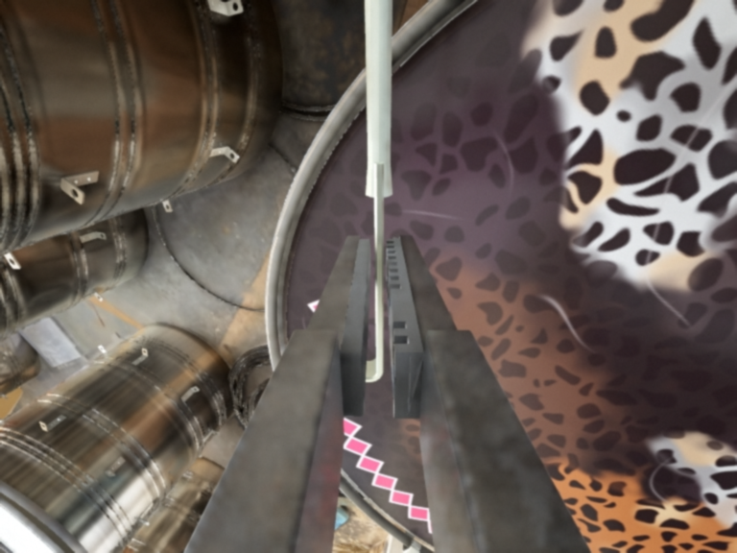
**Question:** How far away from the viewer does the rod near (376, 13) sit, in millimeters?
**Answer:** approx. 62 mm

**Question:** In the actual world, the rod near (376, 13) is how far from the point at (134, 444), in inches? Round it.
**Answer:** approx. 36 in

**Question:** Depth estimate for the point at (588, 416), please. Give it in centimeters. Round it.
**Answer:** approx. 17 cm

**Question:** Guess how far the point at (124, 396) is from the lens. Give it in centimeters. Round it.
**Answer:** approx. 76 cm

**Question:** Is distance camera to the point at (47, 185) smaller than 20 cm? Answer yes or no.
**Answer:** no

